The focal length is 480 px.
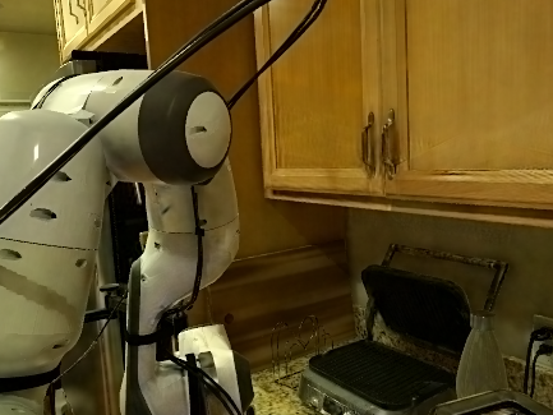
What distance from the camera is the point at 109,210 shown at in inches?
44.16

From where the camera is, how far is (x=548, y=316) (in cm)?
104.2

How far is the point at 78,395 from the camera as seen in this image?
1428 millimetres

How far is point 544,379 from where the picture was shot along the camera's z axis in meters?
1.04

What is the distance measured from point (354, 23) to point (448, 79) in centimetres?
26.3

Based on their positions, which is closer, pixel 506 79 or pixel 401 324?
pixel 506 79

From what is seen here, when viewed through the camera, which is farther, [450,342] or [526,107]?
[450,342]

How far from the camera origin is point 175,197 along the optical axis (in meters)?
0.52

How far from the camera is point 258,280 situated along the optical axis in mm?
1321

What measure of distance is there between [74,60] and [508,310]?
44.72 inches

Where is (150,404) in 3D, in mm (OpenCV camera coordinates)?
(-163, 253, 607)

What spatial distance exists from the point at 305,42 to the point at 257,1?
886 mm

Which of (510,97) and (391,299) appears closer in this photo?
(510,97)

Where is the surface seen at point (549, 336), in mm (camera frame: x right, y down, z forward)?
(564, 267, 1005)

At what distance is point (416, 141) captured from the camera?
88.5 cm

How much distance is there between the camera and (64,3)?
177.9 centimetres

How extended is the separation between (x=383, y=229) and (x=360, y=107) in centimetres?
50.8
